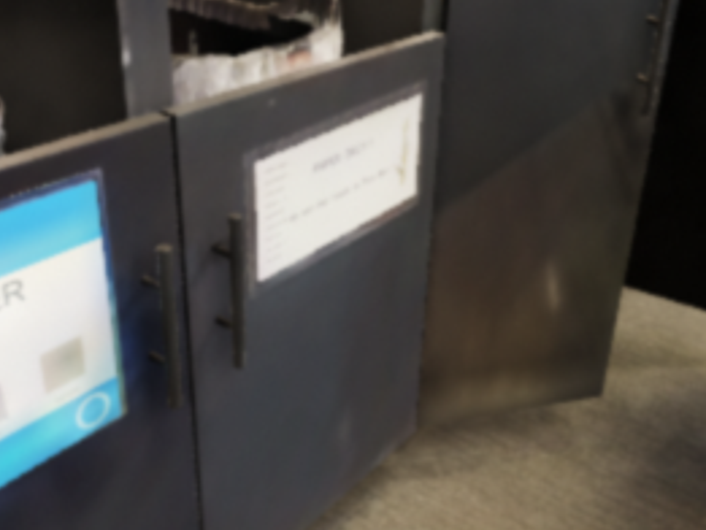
Prompt: Please report the distance between the lens and the cabinet door at (290,336).
Response: Looking through the camera, the cabinet door at (290,336) is about 915 mm away.

Prompt: Please report the distance between the lens and the surface at (361,428).
Response: Looking through the camera, the surface at (361,428) is about 1106 mm away.

Prompt: Please report the distance between the lens and the surface at (620,266).
Response: Looking through the camera, the surface at (620,266) is about 1205 mm away.

